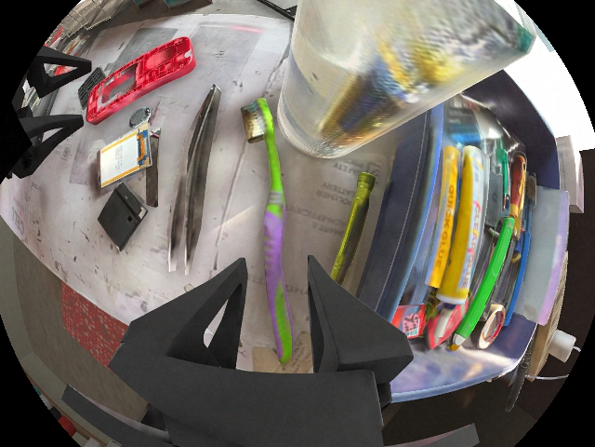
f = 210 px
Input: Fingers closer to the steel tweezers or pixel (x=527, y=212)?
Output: steel tweezers
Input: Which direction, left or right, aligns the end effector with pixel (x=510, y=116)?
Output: right
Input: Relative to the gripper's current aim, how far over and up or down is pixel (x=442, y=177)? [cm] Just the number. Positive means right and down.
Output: 12.3, -4.3
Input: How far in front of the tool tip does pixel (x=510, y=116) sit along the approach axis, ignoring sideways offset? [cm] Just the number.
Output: 8.9
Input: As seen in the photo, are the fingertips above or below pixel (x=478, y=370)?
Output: above
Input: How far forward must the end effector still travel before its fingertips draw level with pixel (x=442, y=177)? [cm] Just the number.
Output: 4.4
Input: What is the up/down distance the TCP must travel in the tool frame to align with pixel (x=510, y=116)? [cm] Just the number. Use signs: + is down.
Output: -11.9
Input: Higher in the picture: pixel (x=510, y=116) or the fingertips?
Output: pixel (x=510, y=116)
